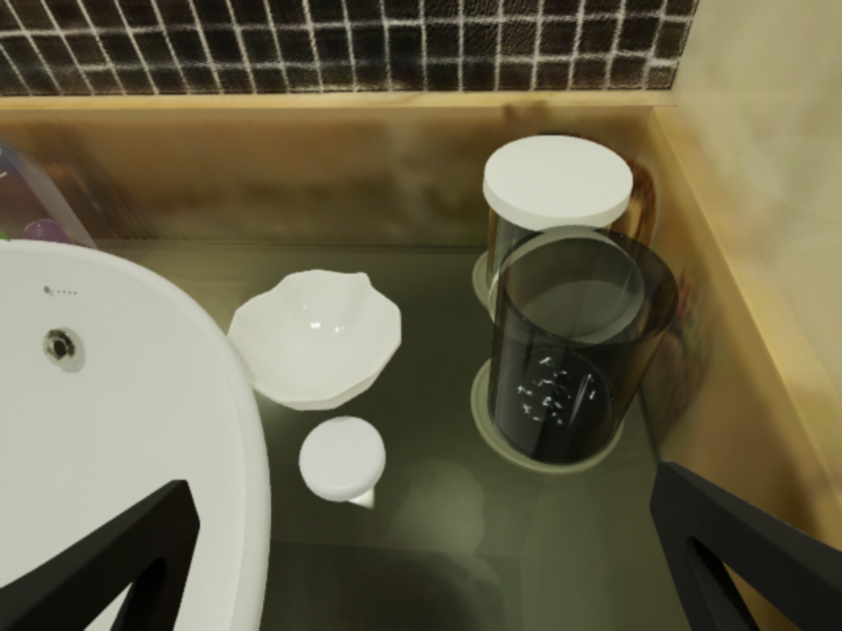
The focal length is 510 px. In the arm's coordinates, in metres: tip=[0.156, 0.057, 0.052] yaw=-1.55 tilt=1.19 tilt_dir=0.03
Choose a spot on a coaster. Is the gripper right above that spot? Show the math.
Coaster: at (494, 438)
Spot straight below the gripper: (437, 629)
Error right in the picture ≈ 0.035 m
Error up in the picture ≈ 0.086 m
Picture right, in the arm's axes = (cos(yaw), sin(yaw)) = (cos(-1.55), sin(-1.55)) = (0.021, -1.000)
Picture up, in the arm's axes = (-sin(yaw), cos(yaw)) = (1.000, 0.021)
Move = error right × picture right + error up × picture up = 0.035 × (0.021, -1.000) + 0.086 × (1.000, 0.021) = (0.087, -0.033) m
Target = tip + move = (0.156, 0.057) + (0.087, -0.033) = (0.243, 0.024) m
Distance to move = √(0.087² + (-0.033)²) = 0.093 m
Lined up (within 0.02 m)? 0.093 ≥ 0.02, so no
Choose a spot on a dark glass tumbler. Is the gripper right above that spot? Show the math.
Dark glass tumbler: at (582, 279)
Spot straight below the gripper: (437, 629)
Error right in the picture ≈ 0.081 m
Error up in the picture ≈ 0.135 m
Picture right, in the arm's axes = (cos(yaw), sin(yaw)) = (cos(-1.55), sin(-1.55)) = (0.021, -1.000)
Picture up, in the arm's axes = (-sin(yaw), cos(yaw)) = (1.000, 0.021)
Move = error right × picture right + error up × picture up = 0.081 × (0.021, -1.000) + 0.135 × (1.000, 0.021) = (0.137, -0.078) m
Target = tip + move = (0.156, 0.057) + (0.137, -0.078) = (0.293, -0.021) m
Distance to move = √(0.137² + (-0.078)²) = 0.158 m
Lined up (within 0.02 m)? 0.158 ≥ 0.02, so no
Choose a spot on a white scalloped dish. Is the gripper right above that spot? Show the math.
White scalloped dish: at (344, 318)
Spot straight below the gripper: (437, 629)
Error right in the picture ≈ -0.049 m
Error up in the picture ≈ 0.167 m
Picture right, in the arm's axes = (cos(yaw), sin(yaw)) = (cos(-1.55), sin(-1.55)) = (0.021, -1.000)
Picture up, in the arm's axes = (-sin(yaw), cos(yaw)) = (1.000, 0.021)
Move = error right × picture right + error up × picture up = -0.049 × (0.021, -1.000) + 0.167 × (1.000, 0.021) = (0.166, 0.053) m
Target = tip + move = (0.156, 0.057) + (0.166, 0.053) = (0.322, 0.110) m
Distance to move = √(0.166² + 0.053²) = 0.174 m
Lined up (within 0.02 m)? 0.174 ≥ 0.02, so no
